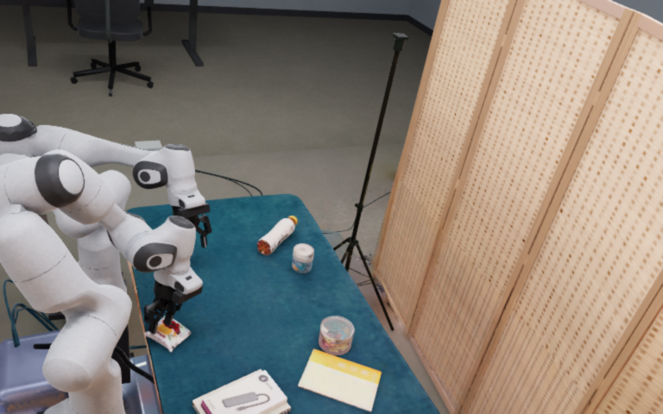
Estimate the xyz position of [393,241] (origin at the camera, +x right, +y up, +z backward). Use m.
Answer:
(0.319, -0.176, -2.979)

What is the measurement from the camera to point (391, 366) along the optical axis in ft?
5.631

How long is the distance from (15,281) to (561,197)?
1.518 metres

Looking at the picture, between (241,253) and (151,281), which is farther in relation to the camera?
(241,253)

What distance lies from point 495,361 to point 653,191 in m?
1.000

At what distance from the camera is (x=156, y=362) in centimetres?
159.1

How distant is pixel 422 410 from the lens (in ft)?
5.249

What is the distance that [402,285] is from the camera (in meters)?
2.882

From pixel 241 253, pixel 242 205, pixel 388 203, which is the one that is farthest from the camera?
pixel 388 203

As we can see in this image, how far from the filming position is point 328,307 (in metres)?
1.885

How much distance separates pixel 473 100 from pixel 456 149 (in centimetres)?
22.4

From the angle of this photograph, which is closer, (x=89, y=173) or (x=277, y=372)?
(x=89, y=173)

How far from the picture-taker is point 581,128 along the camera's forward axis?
1725 mm

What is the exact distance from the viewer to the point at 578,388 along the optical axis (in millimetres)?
1665

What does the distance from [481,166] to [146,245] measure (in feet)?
4.418

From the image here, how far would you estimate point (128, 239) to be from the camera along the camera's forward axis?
1434 millimetres

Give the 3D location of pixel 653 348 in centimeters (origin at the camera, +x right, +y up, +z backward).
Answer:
(78.1, -34.2, -139.7)
